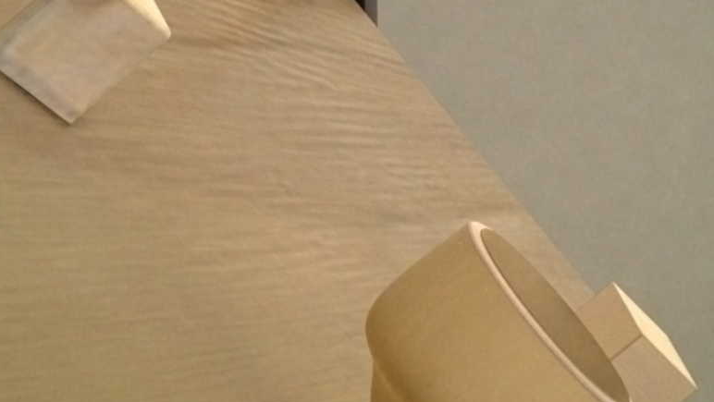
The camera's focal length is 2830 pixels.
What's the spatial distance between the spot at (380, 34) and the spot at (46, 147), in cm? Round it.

49

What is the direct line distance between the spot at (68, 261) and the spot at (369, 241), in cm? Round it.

25

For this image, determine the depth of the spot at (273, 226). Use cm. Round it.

67

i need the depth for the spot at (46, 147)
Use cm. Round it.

55

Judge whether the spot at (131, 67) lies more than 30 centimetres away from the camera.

Yes.

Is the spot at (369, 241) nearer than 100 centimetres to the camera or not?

Yes.

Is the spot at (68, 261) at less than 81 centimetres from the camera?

Yes.

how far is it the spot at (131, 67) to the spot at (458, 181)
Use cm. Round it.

38

